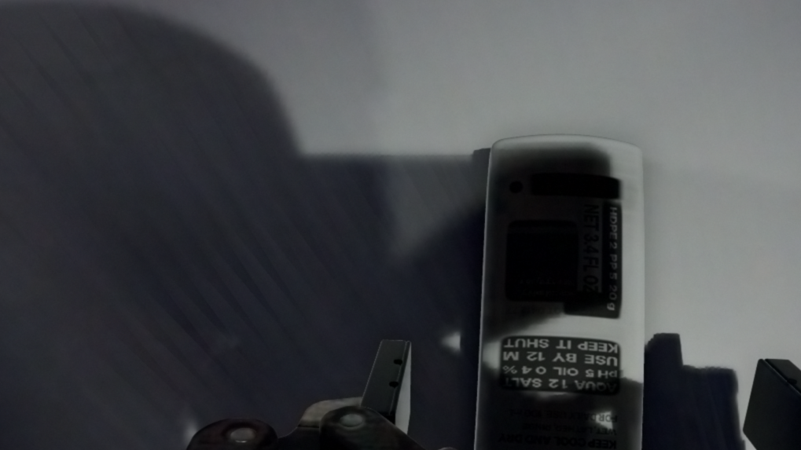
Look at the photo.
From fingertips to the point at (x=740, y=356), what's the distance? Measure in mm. About 65 mm.
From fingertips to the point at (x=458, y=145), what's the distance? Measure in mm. About 86 mm.
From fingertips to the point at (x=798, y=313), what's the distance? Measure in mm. About 84 mm.
